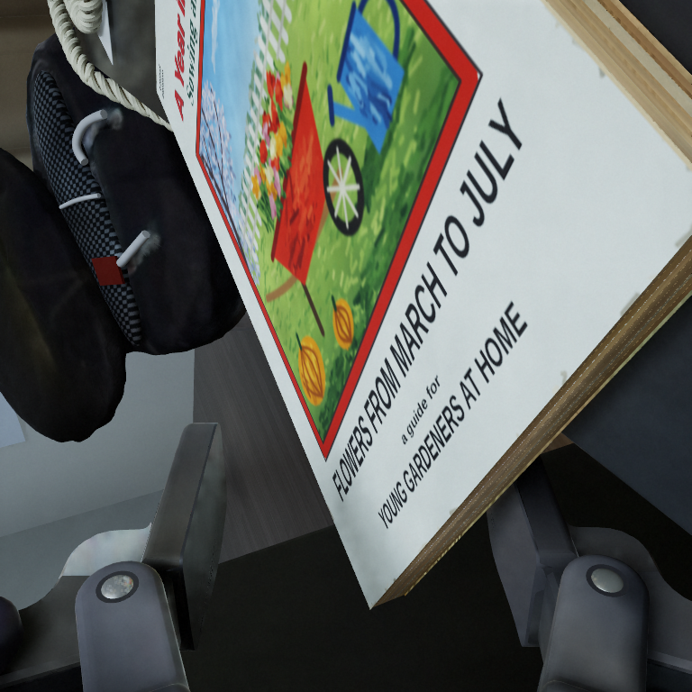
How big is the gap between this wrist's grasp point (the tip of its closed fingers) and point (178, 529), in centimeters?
4.7

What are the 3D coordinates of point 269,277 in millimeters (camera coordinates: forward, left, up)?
(180, 19, 17)

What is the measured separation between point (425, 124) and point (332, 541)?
334mm

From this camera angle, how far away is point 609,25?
74 millimetres

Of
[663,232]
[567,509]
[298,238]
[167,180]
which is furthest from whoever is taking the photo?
[167,180]

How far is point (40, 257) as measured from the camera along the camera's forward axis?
70.4 centimetres

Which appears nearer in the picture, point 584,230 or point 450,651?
point 584,230

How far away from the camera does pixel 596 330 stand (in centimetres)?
7.7

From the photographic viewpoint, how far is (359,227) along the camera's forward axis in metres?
0.13

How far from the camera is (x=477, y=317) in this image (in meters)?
0.10

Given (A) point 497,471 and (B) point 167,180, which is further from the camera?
(B) point 167,180

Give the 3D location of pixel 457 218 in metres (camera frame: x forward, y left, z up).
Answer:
(0.097, -0.015, 0.017)

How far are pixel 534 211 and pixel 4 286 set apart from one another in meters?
0.77

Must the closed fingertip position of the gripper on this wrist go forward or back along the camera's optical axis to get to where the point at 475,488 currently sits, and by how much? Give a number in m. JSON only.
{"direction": "back", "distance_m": 0.038}

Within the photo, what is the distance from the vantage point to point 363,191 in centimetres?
12.1

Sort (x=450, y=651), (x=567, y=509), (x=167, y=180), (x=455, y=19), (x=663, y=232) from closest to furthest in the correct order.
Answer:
(x=663, y=232) < (x=455, y=19) < (x=450, y=651) < (x=567, y=509) < (x=167, y=180)

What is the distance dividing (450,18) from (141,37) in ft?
0.84

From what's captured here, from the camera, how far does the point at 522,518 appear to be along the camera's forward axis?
0.12 metres

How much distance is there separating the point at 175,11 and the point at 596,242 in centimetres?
17.5

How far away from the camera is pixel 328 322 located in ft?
0.49

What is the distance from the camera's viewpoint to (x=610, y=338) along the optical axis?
78 mm

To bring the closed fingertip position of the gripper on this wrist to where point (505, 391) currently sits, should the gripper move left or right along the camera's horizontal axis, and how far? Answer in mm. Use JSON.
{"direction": "right", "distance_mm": 19}

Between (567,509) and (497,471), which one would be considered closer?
(497,471)

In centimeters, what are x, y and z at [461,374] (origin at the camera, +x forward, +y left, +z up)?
(10.5, -1.7, -0.4)

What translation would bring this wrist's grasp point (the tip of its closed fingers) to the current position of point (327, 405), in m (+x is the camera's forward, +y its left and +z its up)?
(0.013, 0.007, 0.008)

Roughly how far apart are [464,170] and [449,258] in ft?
0.04

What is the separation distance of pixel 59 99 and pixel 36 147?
7.4cm
